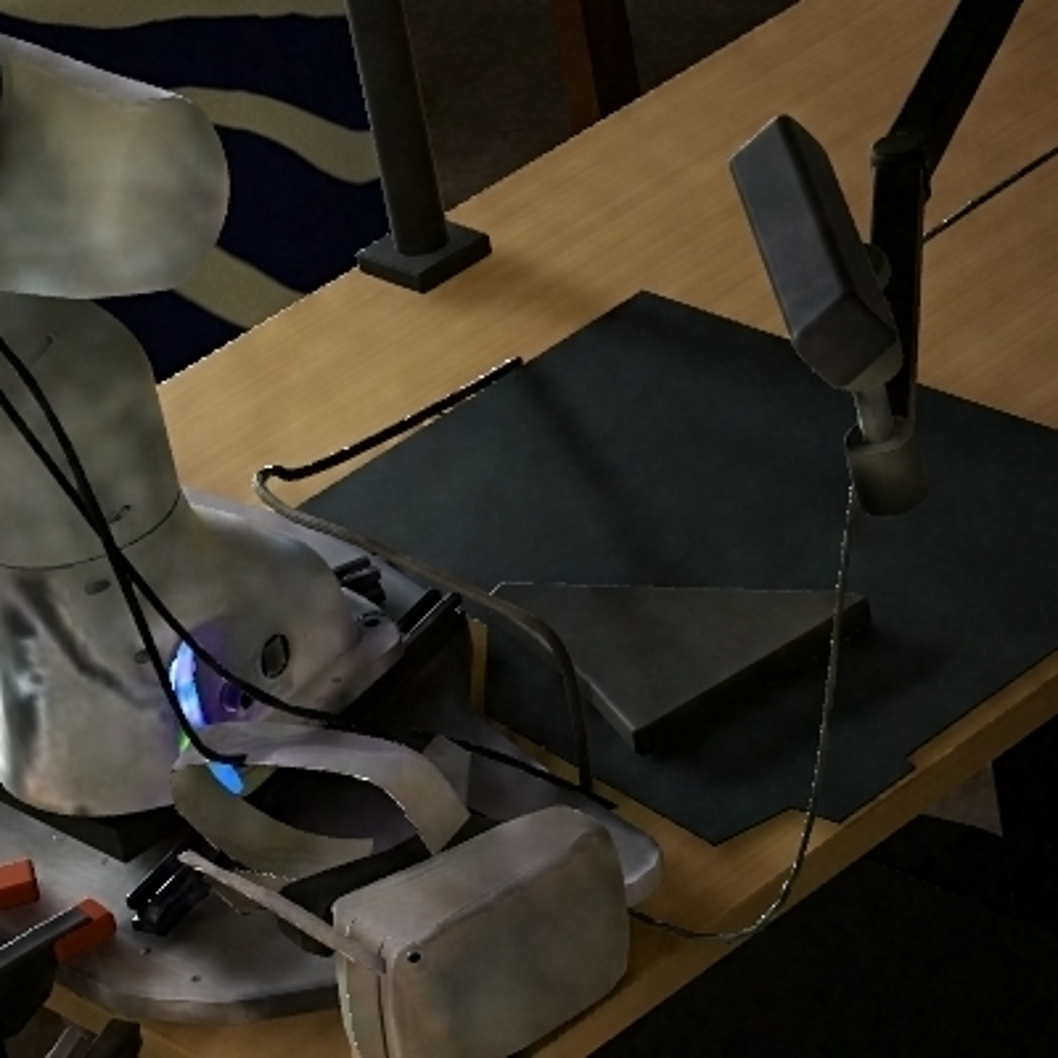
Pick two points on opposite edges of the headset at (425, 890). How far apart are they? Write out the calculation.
Physical span ≈ 20.2 cm
Endpoints: (214, 890), (624, 890)
Apparent span = 624 − 214 = 410 px
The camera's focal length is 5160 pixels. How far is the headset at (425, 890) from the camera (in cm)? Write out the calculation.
Distance = focal length × physical span / apparent span = 5160 × 20.2 / 410 = 254.2 cm
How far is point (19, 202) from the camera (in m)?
2.418
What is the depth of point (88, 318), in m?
2.572
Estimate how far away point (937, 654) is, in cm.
266.8
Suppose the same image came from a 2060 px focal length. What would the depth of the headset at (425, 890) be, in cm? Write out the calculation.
Distance = focal length × physical span / apparent span = 2060 × 20.2 / 410 = 101.5 cm
